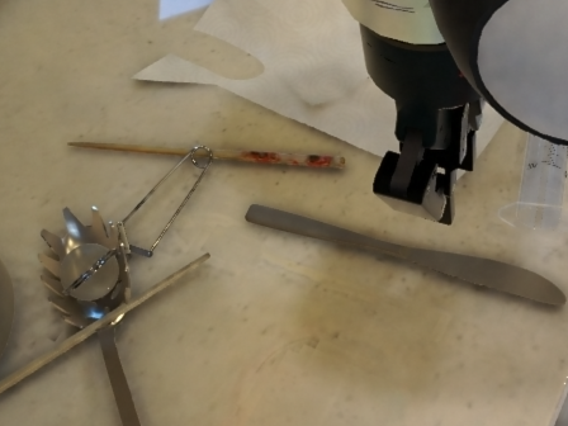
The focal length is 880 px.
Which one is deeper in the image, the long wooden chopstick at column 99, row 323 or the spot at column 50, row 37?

spot at column 50, row 37

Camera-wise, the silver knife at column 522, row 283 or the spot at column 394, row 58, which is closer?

spot at column 394, row 58

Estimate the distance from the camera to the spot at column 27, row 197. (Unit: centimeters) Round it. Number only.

69

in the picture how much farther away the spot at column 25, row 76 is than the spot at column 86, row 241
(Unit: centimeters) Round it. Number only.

12

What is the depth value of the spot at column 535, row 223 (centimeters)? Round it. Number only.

59

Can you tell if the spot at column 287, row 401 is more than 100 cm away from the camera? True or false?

false

